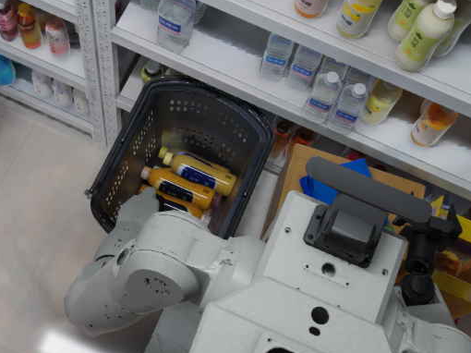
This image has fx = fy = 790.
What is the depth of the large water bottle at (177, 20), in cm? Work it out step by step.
Real size ≈ 9.1 cm
Opposite edges: (157, 18), (192, 23)
Apparent size = √((192 − 157)² + (23 − 18)²) = 35 px
Depth = focal length × real size / apparent size = 790 × 9.1 / 35 = 205.4 cm
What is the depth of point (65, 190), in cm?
282.0
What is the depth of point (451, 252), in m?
2.189
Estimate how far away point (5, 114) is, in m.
2.915
